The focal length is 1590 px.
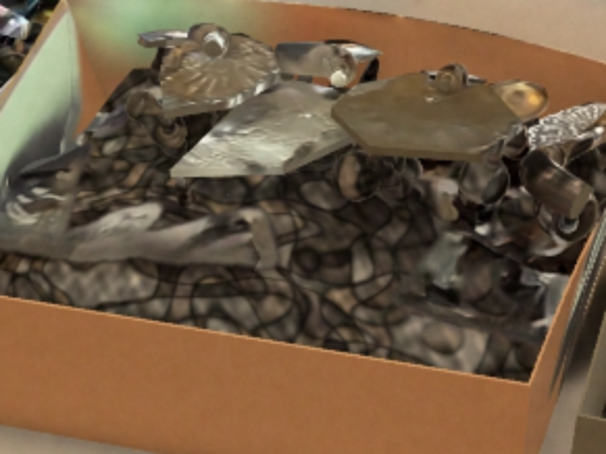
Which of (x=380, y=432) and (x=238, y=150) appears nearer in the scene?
(x=380, y=432)

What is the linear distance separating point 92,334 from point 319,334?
4.59 inches

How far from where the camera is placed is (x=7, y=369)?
0.836m

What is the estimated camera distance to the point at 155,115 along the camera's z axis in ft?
2.917

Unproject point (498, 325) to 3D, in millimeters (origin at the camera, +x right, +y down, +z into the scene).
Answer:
(102, 52, 829)

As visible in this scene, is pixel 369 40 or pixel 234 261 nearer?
pixel 234 261

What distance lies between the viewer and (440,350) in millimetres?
822

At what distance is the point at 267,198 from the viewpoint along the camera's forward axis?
34.79 inches

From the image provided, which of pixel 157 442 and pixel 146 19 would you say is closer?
pixel 157 442

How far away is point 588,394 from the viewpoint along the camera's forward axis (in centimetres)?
74.4

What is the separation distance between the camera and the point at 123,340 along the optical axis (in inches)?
31.25

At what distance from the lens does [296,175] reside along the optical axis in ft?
2.943

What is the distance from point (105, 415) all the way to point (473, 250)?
21.7cm

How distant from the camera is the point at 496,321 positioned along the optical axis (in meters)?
0.833

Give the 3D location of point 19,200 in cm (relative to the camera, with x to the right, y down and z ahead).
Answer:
(-16.2, -1.5, 91.3)

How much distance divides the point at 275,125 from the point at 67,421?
201 mm

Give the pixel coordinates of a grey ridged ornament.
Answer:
[188,69]

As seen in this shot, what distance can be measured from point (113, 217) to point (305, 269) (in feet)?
0.382
